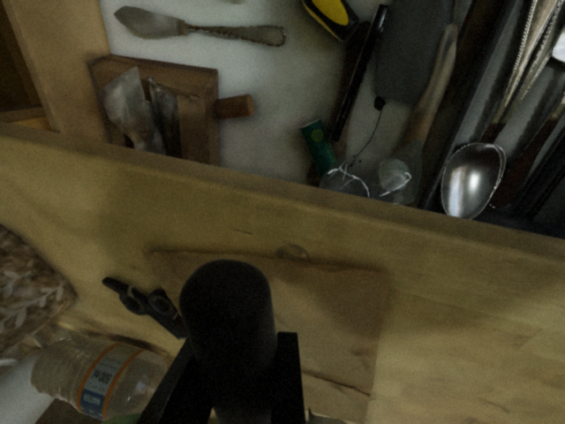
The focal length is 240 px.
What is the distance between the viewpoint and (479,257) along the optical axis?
0.124 m

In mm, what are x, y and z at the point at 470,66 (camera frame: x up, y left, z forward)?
(140, -181, 233)

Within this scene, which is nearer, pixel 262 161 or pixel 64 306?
pixel 64 306

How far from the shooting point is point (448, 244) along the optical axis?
0.124m

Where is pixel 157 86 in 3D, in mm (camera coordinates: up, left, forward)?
(140, 139, 269)

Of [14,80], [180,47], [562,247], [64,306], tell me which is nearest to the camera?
[562,247]

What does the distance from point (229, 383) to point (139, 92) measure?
1.003ft

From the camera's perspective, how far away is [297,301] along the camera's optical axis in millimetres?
170

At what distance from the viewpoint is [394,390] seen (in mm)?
203

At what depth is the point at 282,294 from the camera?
0.559ft

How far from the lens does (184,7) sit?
26.7 cm

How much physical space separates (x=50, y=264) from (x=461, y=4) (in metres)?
0.447

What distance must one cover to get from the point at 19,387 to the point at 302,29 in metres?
0.566

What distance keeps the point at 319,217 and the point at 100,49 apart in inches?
14.08

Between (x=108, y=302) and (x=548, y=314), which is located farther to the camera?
(x=108, y=302)

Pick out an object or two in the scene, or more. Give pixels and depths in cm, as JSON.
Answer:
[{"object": "metal utensil", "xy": [551, 28], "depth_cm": 19.8}, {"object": "grey spatula", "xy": [415, 46], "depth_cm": 23.1}, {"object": "metal spoon", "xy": [468, 164], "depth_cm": 25.9}, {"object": "yellow black screwdriver", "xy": [327, 12], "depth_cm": 21.7}, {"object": "small translucent bag", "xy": [133, 107], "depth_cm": 27.1}]

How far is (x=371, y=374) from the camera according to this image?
195 mm

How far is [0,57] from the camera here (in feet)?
3.829
